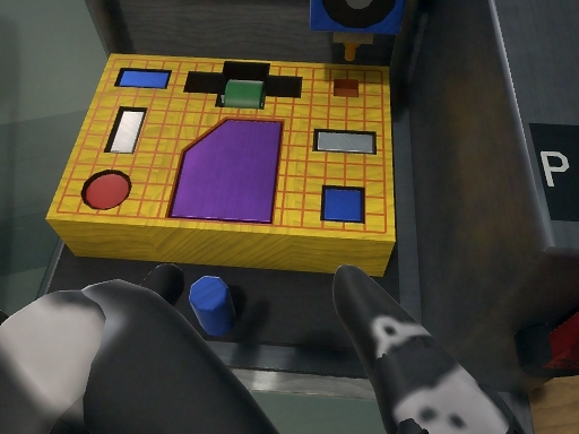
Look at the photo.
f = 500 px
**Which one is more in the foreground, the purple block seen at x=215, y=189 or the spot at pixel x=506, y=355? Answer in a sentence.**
The spot at pixel x=506, y=355 is in front.

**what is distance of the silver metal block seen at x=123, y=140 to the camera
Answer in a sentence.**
The silver metal block seen at x=123, y=140 sits about 249 mm away.

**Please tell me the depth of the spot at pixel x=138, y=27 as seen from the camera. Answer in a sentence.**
I'd estimate 305 mm.

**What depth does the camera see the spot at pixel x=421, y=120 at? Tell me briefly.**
Looks like 286 mm.

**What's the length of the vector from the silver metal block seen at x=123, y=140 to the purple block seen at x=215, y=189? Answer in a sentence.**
I get 57 mm.

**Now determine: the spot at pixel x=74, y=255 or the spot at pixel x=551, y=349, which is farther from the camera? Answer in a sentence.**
The spot at pixel x=74, y=255 is further away.

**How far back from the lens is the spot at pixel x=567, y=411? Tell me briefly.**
Around 256 mm.

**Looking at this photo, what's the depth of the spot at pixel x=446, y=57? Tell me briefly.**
About 237 mm from the camera.

